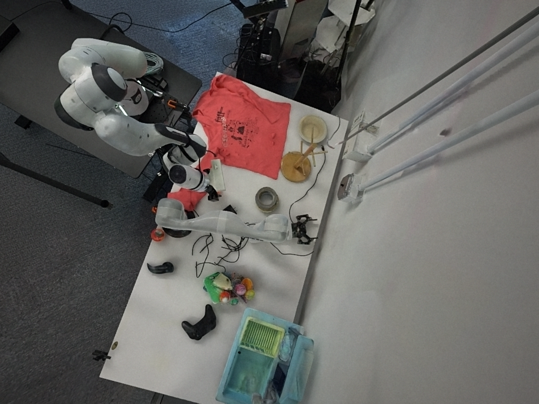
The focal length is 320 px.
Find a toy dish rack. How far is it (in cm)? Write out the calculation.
Pixel: (279, 330)
Opposite edges: (242, 330), (281, 343)
Span in the image = √((281 − 242)² + (343 − 330)²) = 41 px
Real span ≈ 18.4 cm
Distance from the camera = focal length × real span / span in the image = 320 × 18.4 / 41 = 143.6 cm
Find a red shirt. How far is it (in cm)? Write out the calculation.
Pixel: (247, 128)
Opposite edges: (197, 120), (286, 131)
Span in the image = √((286 − 197)² + (131 − 120)²) = 90 px
Real span ≈ 46.6 cm
Distance from the camera = focal length × real span / span in the image = 320 × 46.6 / 90 = 165.7 cm
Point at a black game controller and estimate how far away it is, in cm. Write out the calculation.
Pixel: (200, 331)
Opposite edges: (186, 333), (214, 314)
Span in the image = √((214 − 186)² + (333 − 314)²) = 34 px
Real span ≈ 14.6 cm
Distance from the camera = focal length × real span / span in the image = 320 × 14.6 / 34 = 137.4 cm
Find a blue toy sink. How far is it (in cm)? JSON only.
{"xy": [291, 367], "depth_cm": 123.7}
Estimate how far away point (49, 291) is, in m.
2.07
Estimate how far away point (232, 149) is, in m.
1.65
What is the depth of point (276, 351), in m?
1.44
